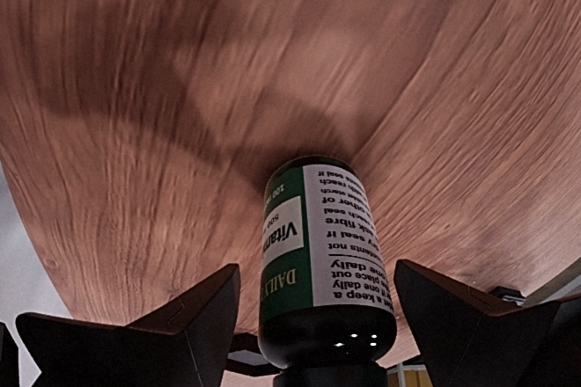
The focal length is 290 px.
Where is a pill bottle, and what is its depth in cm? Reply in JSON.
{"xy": [327, 276], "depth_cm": 8.3}
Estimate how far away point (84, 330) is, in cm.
3.6
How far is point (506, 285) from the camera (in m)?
0.234
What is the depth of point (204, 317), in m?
0.070
